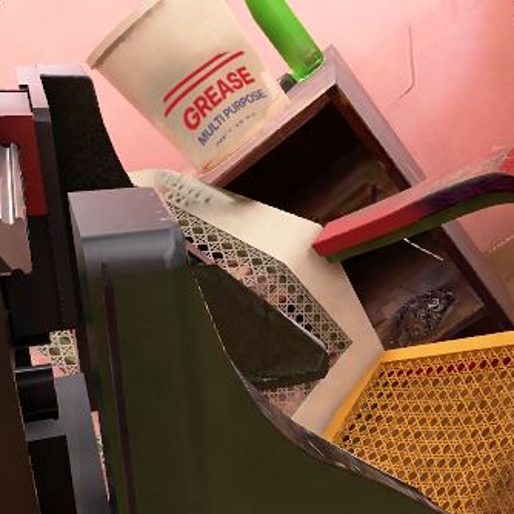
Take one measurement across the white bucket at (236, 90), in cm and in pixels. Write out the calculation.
Real size ≈ 23.9 cm
Opposite edges: (147, 119), (241, 26)
Size in pixels = √((241 − 147)² + (119 − 26)²) = 132 px
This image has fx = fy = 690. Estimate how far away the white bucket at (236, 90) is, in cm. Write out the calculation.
Distance from the camera = focal length × real size / size in pixels = 690 × 23.9 / 132 = 124.9 cm
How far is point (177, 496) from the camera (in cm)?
9.7
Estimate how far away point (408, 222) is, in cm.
78.7
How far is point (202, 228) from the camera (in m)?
0.939
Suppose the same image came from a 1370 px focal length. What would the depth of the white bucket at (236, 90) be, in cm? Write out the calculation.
Distance from the camera = focal length × real size / size in pixels = 1370 × 23.9 / 132 = 248.1 cm
